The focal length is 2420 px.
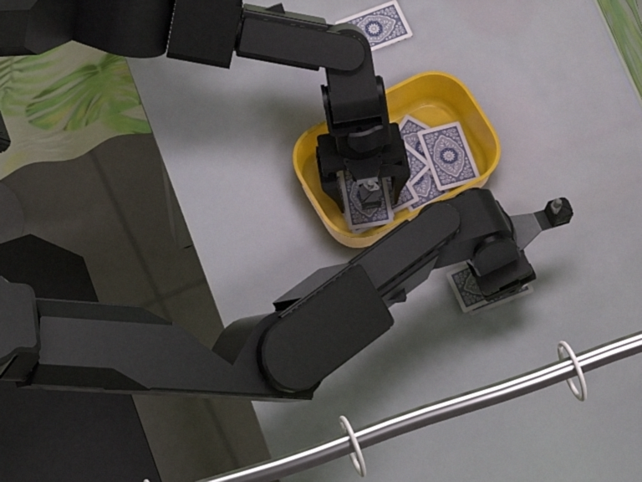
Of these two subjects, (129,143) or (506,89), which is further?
(129,143)

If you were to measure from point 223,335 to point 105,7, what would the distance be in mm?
426

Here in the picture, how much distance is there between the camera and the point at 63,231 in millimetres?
3835

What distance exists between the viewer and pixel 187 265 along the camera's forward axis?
12.509 ft

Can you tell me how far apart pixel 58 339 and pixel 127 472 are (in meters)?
0.94

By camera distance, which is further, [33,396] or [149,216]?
[149,216]

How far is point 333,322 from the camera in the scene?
2.65m

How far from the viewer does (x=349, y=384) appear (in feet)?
9.69

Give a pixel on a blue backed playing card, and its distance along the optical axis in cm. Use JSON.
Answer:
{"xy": [408, 124], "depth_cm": 308.2}

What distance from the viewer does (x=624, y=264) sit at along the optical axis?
301.6 centimetres

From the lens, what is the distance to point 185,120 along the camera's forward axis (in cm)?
309.2

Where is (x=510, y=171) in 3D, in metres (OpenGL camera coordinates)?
(0.239, 0.088, -3.065)

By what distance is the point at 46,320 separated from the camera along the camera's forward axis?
251.1 cm

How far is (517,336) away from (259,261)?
0.33 metres

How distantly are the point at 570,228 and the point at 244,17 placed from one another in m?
0.51

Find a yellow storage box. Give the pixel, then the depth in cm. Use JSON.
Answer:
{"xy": [433, 93], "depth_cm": 308.5}

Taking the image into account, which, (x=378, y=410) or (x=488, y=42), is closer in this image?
(x=378, y=410)

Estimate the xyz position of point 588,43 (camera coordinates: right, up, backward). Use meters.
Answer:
(0.347, 0.255, -3.134)

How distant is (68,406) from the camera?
346.6 cm
